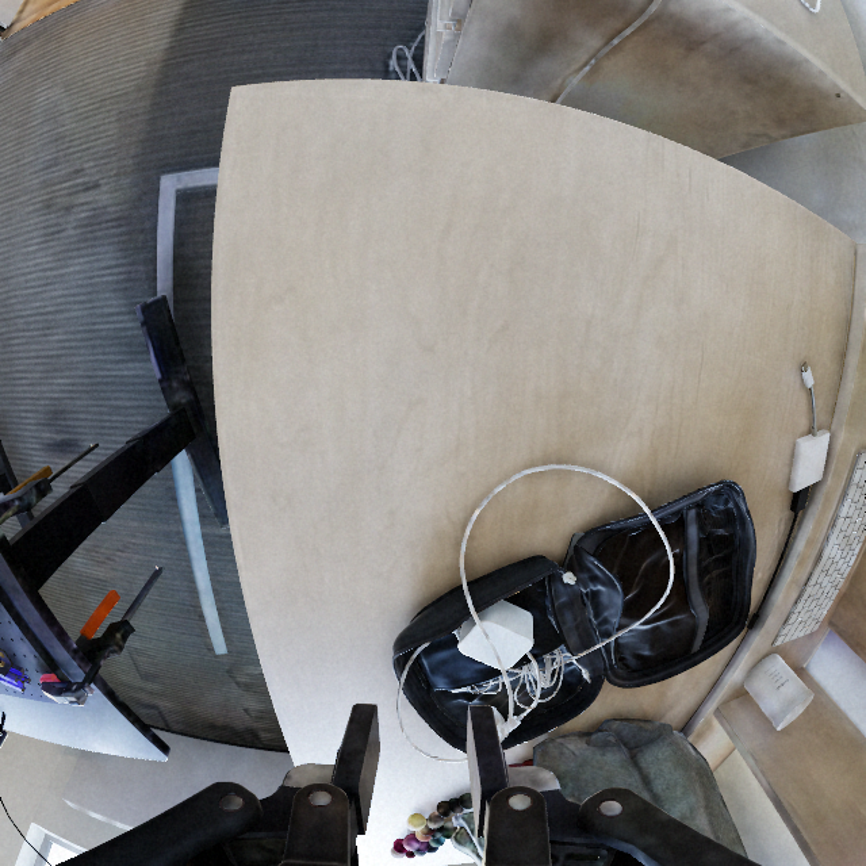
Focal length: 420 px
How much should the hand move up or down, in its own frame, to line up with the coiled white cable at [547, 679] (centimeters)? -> The gripper should go 11.4 centimeters down.
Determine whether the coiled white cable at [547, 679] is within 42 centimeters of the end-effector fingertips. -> Yes
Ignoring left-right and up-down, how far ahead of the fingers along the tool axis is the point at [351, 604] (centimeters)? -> 18.9 centimeters in the pointing direction.
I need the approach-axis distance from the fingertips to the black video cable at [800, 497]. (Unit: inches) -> About 8.0 inches, forward only.
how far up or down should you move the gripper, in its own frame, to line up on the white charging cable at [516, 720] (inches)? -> It's 6.8 inches down.
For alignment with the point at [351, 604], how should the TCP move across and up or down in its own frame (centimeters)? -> Shift 5.9 centimeters left and 3.6 centimeters down.
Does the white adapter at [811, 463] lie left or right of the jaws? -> My answer: right.
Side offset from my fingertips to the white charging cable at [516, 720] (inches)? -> 3.1 inches right, approximately.
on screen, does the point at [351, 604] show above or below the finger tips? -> In the picture, the point at [351, 604] is above the finger tips.
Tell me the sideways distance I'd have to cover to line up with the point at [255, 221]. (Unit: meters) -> Best guess: 0.099 meters left.
